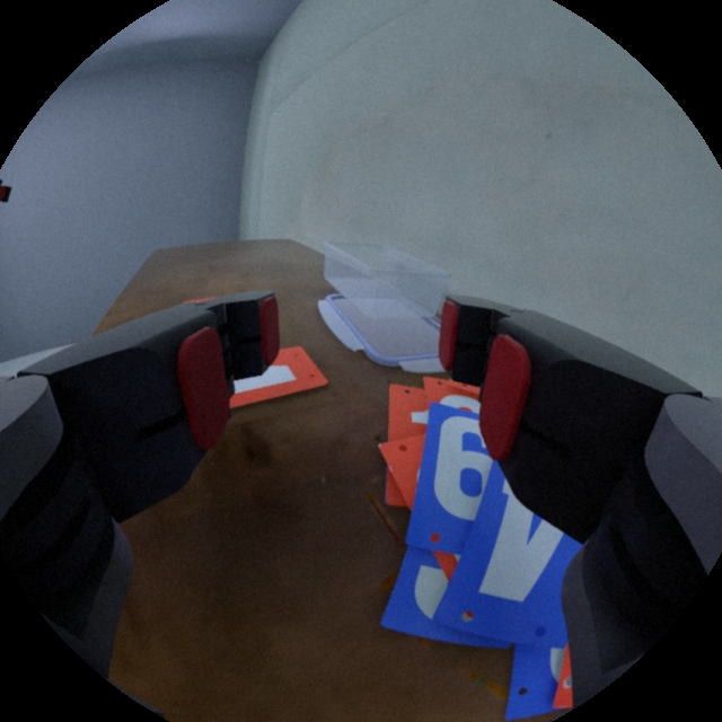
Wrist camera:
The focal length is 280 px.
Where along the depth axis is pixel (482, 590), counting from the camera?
approximately 107 millimetres
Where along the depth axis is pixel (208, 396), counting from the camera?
approximately 73 millimetres
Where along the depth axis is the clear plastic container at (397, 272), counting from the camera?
approximately 366 millimetres
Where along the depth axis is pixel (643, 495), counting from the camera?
approximately 25 millimetres
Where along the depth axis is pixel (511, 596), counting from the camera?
approximately 98 millimetres
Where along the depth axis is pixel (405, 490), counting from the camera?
approximately 174 millimetres
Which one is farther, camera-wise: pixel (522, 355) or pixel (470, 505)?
pixel (470, 505)
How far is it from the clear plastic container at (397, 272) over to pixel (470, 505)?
approximately 299 millimetres
